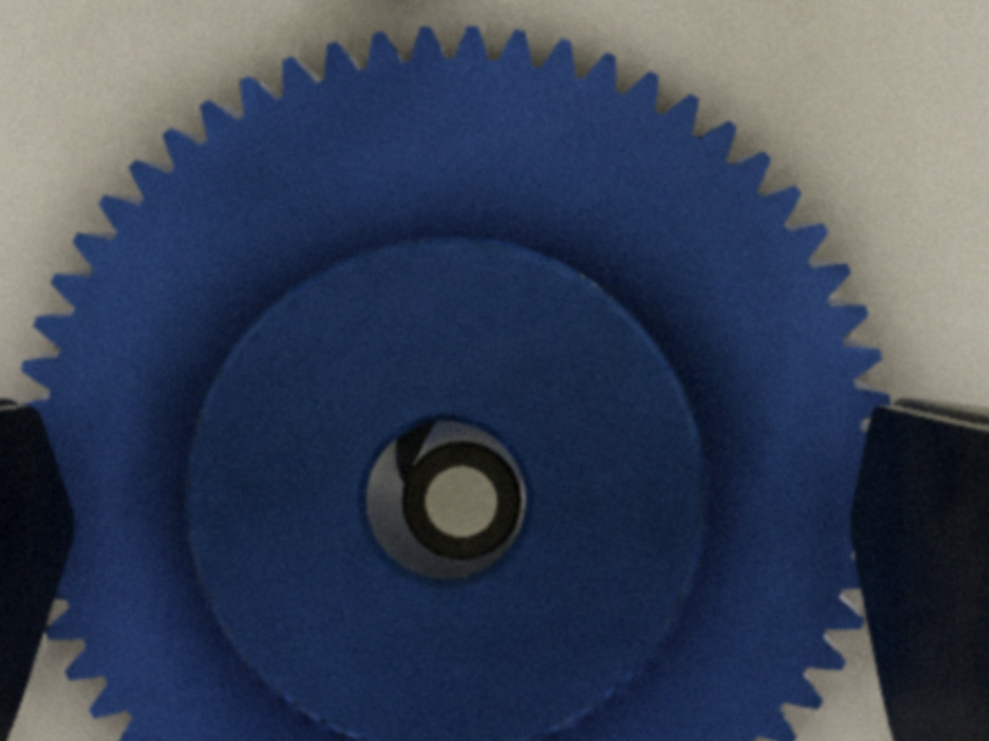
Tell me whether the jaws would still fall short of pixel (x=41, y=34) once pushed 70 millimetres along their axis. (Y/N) N
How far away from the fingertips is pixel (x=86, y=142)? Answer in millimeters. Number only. 41
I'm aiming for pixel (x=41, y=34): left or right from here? left
